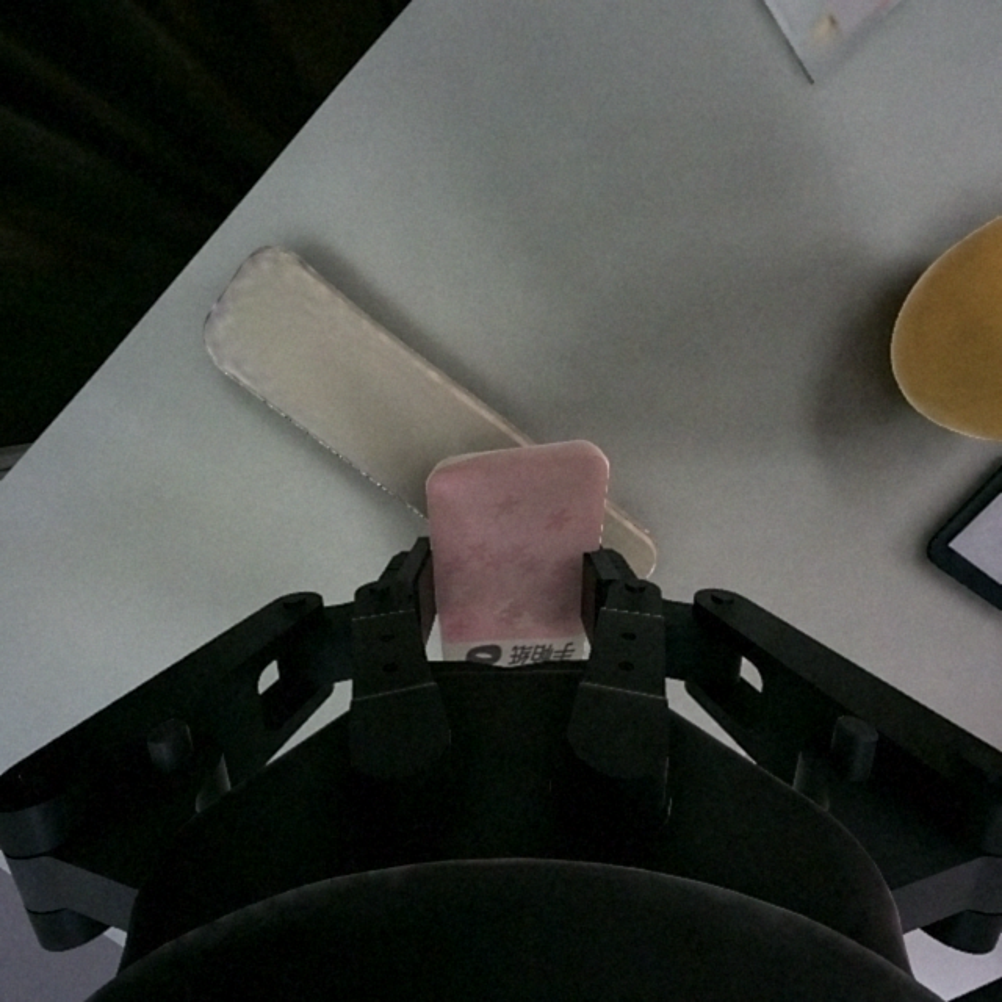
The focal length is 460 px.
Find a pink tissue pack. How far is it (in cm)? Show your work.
Position in the image: (519, 542)
Edge pixels: (433, 563), (599, 548)
Apparent size = √((599 − 433)² + (563 − 548)²) = 167 px
Physical size ≈ 5.0 cm
Distance = focal length × physical size ÷ apparent size = 460 × 5.0 ÷ 167 = 13.8 cm
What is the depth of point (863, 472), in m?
0.202
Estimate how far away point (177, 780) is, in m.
0.068
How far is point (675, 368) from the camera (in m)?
0.191
